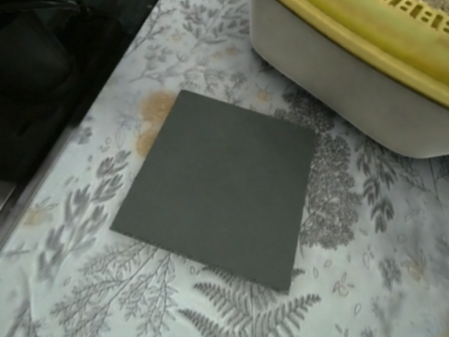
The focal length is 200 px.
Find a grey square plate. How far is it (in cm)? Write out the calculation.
Location: (220, 173)
Opposite edges: (146, 155), (302, 213)
Span in the image = √((302 - 146)² + (213 - 155)²) = 166 px
True span ≈ 12.6 cm
Distance = focal length · true span / span in the image = 200 · 12.6 / 166 = 15.2 cm
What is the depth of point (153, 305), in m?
0.140
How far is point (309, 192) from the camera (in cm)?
17.5
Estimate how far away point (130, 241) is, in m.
0.154
